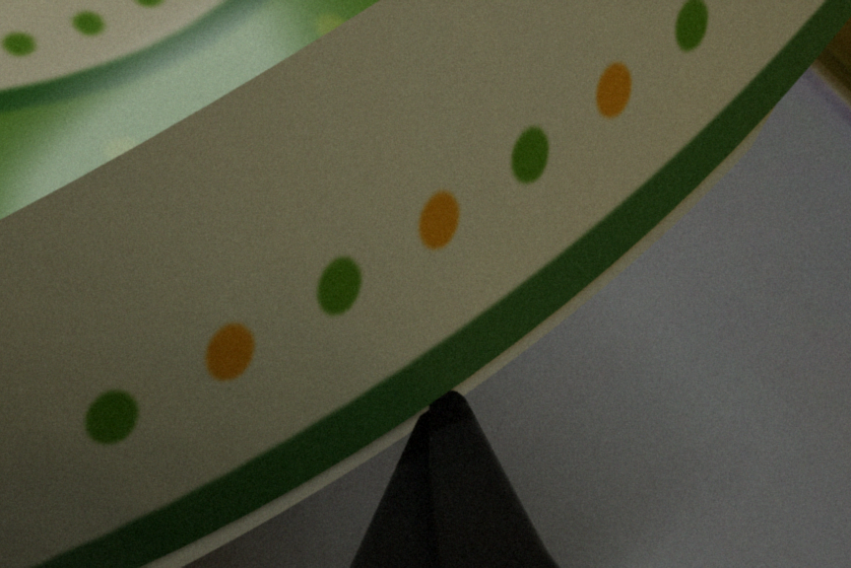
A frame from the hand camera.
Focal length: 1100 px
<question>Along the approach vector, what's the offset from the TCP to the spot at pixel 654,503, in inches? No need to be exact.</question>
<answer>4 in</answer>
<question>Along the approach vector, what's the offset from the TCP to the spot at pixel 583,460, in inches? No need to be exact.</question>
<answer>4 in</answer>
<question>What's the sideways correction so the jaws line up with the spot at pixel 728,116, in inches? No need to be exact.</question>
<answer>right by 1 in</answer>
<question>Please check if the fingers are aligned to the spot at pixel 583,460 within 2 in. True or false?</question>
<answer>false</answer>
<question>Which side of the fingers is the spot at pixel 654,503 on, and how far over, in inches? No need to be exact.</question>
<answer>right by 2 in</answer>
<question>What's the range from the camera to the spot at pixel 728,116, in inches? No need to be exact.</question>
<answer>4 in</answer>
